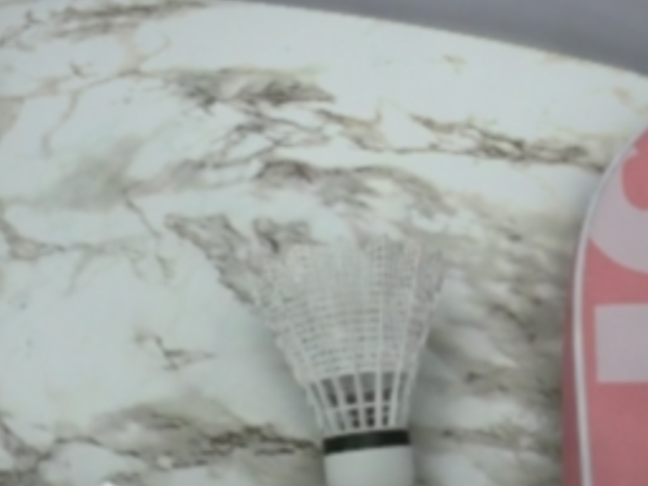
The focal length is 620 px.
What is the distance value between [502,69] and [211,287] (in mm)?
181

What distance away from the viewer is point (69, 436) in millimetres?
210

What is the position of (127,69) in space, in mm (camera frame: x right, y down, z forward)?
(-118, -102, 345)

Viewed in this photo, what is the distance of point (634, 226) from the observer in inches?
7.97

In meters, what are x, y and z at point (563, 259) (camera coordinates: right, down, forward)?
(0.092, 0.007, 0.225)

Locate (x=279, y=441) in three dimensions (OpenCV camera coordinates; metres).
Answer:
(-0.015, 0.067, 0.200)

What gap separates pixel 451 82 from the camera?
29.6cm

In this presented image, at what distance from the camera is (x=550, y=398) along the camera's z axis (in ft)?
0.634

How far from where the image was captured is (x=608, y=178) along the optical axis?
21.8cm

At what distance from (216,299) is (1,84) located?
0.249 metres

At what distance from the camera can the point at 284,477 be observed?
7.55 inches

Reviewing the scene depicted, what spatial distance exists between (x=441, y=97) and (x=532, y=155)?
0.186 ft

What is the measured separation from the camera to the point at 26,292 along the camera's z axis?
0.835 feet

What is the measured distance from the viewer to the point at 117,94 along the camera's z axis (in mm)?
331

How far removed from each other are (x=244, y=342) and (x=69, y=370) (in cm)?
7.3

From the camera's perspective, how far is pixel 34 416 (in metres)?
0.217

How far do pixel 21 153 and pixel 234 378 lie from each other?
0.640ft
